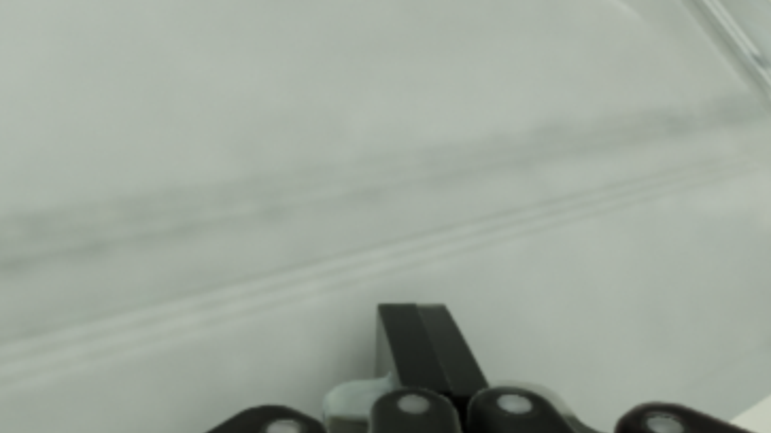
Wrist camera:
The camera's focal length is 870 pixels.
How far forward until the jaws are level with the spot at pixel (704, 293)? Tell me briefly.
Something like 6.6 centimeters.

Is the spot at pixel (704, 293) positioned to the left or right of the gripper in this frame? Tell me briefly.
I'd say right.

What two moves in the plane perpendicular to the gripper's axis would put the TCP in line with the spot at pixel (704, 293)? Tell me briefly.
You'd move 9.0 centimeters right and 1.5 centimeters down.

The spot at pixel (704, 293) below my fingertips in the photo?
No.

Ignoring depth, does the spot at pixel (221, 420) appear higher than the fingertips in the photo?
No.

